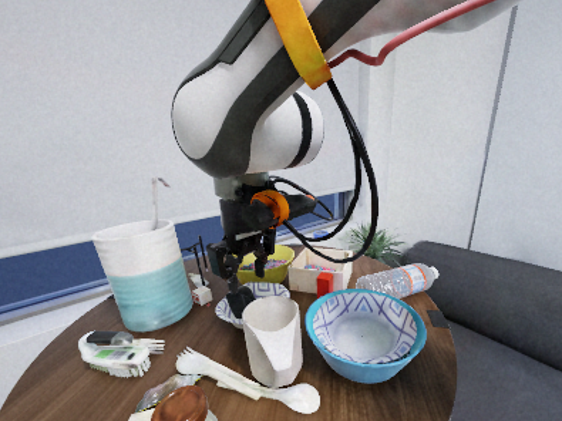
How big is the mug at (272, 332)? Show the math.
Physical size: about 12.3 cm
Edges: (268, 296), (279, 386)
Size in pixels = sqrt((279 - 268)^2 + (386 - 296)^2) = 91 px
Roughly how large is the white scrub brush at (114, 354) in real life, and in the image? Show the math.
Physical size: about 10.4 cm
Edges: (82, 354), (149, 354)
Size in pixels = 149 - 82 = 67 px
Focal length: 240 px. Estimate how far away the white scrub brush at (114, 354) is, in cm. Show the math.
Depth = focal length * physical size / size in pixels = 240 * 10.4 / 67 = 37.3 cm
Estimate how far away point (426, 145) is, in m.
1.501
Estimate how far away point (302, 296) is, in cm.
55.4
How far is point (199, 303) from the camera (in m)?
0.535
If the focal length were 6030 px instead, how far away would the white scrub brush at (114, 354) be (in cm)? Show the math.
Depth = focal length * physical size / size in pixels = 6030 * 10.4 / 67 = 936.0 cm
